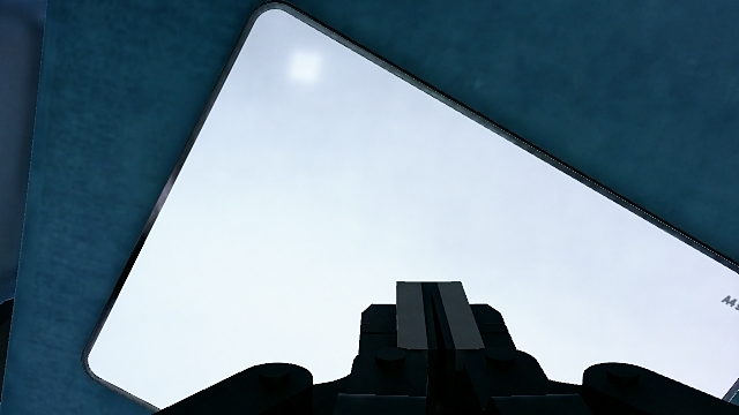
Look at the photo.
Point column 230, row 280 lies at roughly forty-five centimetres from the camera.
Point column 146, row 371 lies at roughly forty-seven centimetres from the camera.
Point column 583, row 214 lies at roughly forty-two centimetres from the camera.
